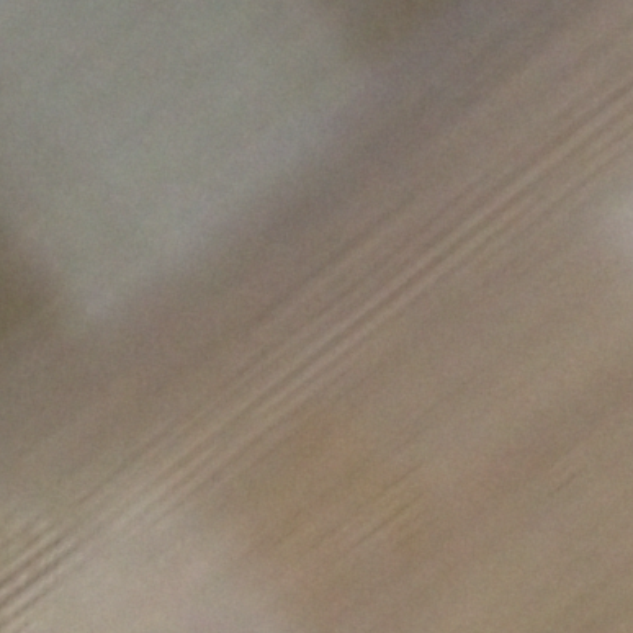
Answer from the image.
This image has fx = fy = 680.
- Tell me how far it is between pixel (296, 74) and pixel (257, 202). I need it in cm. Digits only.
= 3.8
- please estimate depth for pixel (296, 74)
I need it in cm. Digits only.
= 20.4
- I'd like the distance from the camera to pixel (473, 430). I need it in cm. Digits only.
= 20.4
- In this picture, how far from the camera is pixel (373, 363) in cm? Digits only.
= 20.5
